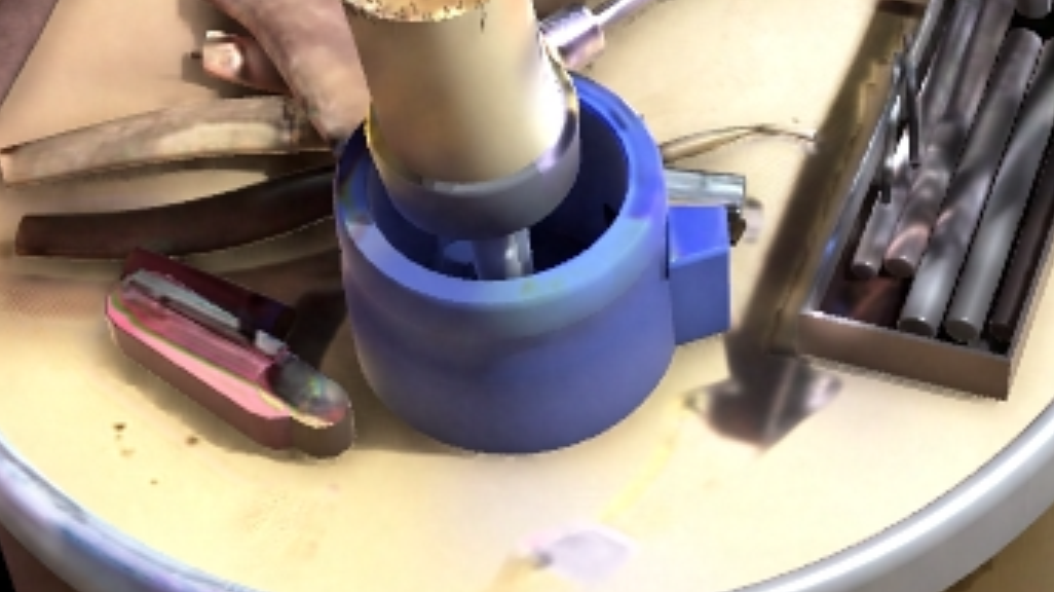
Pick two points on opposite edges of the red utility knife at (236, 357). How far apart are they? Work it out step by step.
Physical size ~ 2.6 cm
Edge pixels: (203, 408), (255, 330)
Size in pixels = sqrt((255 - 203)**2 + (408 - 330)**2) = 94 px
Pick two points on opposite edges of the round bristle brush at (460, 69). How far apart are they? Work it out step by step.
Physical size ~ 4.6 cm
Edge pixels: (370, 101), (542, 42)
Size in pixels = sqrt((542 - 370)**2 + (101 - 42)**2) = 182 px
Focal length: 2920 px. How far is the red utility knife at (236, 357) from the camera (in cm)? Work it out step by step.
Distance = focal length * physical size / size in pixels = 2920 * 2.6 / 94 = 80.8 cm
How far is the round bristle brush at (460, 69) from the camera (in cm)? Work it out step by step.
Distance = focal length * physical size / size in pixels = 2920 * 4.6 / 182 = 73.8 cm
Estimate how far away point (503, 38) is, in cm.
72.4
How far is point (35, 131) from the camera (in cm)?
87.9
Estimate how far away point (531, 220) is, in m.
0.777
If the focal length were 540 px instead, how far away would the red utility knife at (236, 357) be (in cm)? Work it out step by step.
Distance = focal length * physical size / size in pixels = 540 * 2.6 / 94 = 14.9 cm
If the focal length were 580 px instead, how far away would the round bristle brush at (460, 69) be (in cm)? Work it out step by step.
Distance = focal length * physical size / size in pixels = 580 * 4.6 / 182 = 14.7 cm
